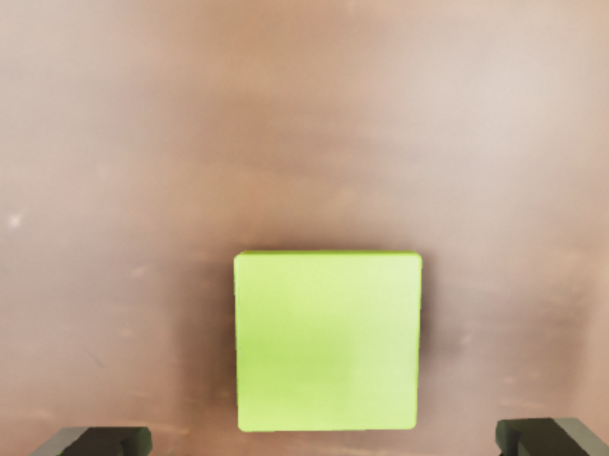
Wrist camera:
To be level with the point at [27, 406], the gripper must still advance 0.038 meters.
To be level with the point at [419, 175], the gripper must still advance 0.039 meters.
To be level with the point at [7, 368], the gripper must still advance 0.038 meters.
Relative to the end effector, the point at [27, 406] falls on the left.
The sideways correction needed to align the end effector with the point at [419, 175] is 0.025 meters to the right.
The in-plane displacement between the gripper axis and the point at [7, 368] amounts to 0.089 meters to the left and 0.004 meters up.
